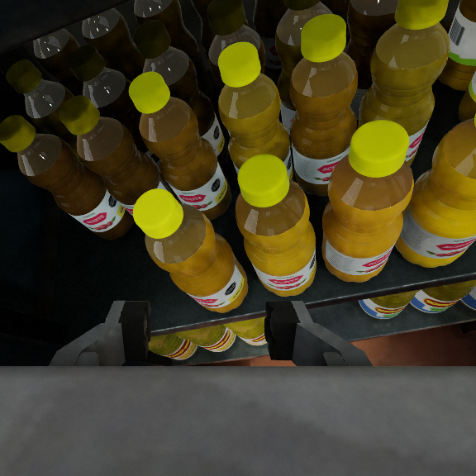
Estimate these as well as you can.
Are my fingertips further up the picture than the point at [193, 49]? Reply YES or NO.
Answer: NO
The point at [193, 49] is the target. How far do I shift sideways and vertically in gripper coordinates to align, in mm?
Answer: left by 12 mm, up by 132 mm
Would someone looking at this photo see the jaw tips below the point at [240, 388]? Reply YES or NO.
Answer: NO
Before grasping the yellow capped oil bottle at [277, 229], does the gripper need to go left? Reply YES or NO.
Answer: NO
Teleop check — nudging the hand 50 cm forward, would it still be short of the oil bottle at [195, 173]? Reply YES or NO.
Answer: NO
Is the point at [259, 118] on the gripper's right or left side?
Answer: right
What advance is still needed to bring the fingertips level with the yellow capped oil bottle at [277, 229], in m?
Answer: 0.100 m
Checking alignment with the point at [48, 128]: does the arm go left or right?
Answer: left
